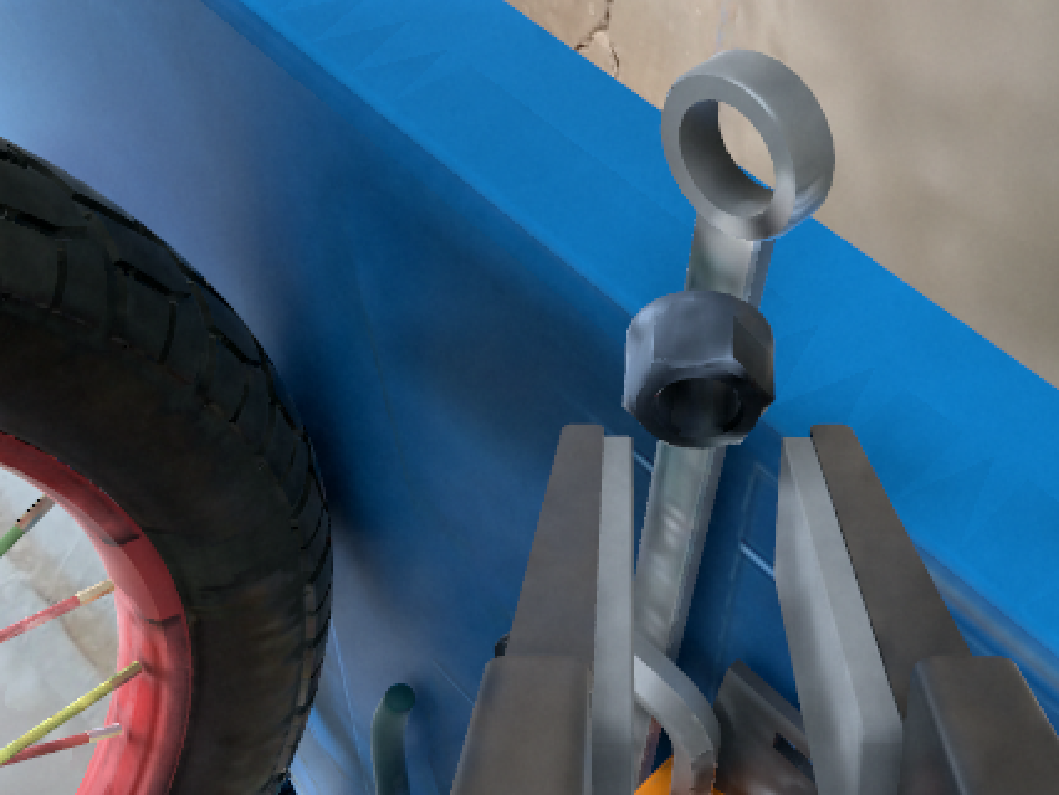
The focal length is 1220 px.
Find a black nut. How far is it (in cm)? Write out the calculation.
Position in the image: (719, 358)
Edge pixels: (699, 291), (699, 449)
Size in the image = 449 - 291 = 158 px
True size: about 1.6 cm
Distance = focal length * true size / size in the image = 1220 * 1.6 / 158 = 12.4 cm
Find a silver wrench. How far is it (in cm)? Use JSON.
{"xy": [799, 162], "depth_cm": 14.1}
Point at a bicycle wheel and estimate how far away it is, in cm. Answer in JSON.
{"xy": [185, 505], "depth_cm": 30.6}
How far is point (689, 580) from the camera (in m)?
0.225
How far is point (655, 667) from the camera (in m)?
0.242
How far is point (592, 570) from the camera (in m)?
0.103
